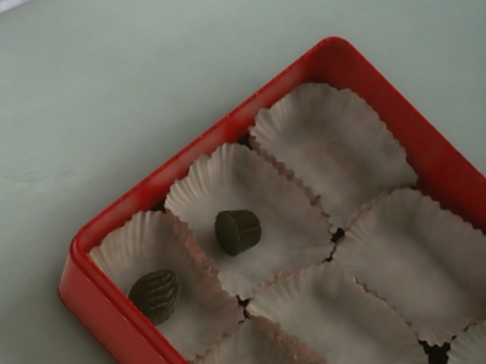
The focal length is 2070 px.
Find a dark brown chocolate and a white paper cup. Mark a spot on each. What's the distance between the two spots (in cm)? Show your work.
Dark brown chocolate: pixel (241, 232), depth ≈ 110.0 cm
White paper cup: pixel (323, 151), depth ≈ 115.4 cm
Difference across the image ≈ 6.7 cm
Depth difference = 115.4 − 110.0 = 5.4 cm
Distance = √(difference across the image² + depth difference²) = √(6.7² + 5.4²) = 8.6 cm
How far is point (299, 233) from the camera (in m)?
1.127
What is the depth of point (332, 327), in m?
1.110
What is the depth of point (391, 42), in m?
1.191
